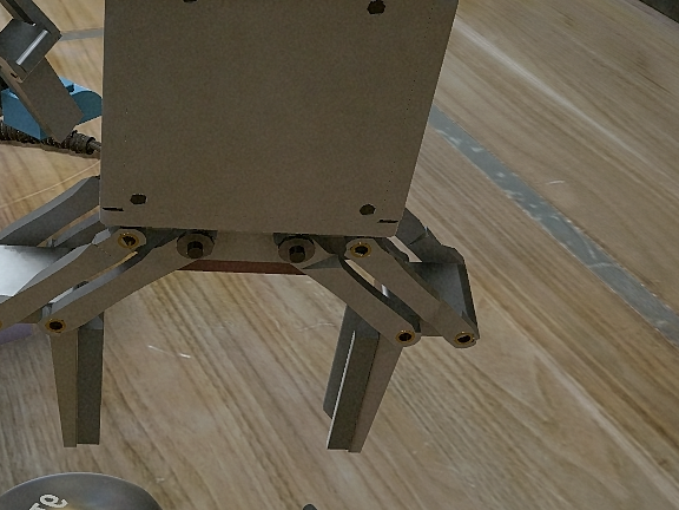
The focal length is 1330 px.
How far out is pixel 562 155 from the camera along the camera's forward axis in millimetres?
863

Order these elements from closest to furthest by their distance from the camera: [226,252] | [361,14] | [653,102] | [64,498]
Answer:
[361,14], [226,252], [64,498], [653,102]

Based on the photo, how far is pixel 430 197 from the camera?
0.806m

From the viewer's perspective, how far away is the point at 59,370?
41.2 centimetres

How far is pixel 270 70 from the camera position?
0.319 m

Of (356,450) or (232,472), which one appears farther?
(232,472)

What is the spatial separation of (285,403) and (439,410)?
0.072 meters

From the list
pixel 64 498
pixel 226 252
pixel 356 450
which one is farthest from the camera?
pixel 64 498

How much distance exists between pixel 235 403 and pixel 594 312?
20.3cm

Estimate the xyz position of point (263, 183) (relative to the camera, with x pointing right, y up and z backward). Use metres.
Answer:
(-0.020, 0.019, -0.347)

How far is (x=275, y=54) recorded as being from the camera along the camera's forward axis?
31.6cm

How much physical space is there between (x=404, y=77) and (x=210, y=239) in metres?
0.076

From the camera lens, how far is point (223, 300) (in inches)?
27.45

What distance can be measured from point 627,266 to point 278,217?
1.396 ft

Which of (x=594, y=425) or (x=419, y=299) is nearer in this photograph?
(x=419, y=299)

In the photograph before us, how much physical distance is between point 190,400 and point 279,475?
0.222 ft

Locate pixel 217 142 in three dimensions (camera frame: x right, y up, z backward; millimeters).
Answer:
(-31, 28, -335)

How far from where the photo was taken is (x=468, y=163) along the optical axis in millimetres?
848

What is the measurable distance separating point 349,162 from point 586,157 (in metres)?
0.542

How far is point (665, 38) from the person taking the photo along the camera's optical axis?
3.455 feet

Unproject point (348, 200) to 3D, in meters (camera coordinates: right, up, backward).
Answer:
(0.002, 0.015, -0.354)

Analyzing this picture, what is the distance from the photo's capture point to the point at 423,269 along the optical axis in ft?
1.376

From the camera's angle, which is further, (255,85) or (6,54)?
(6,54)
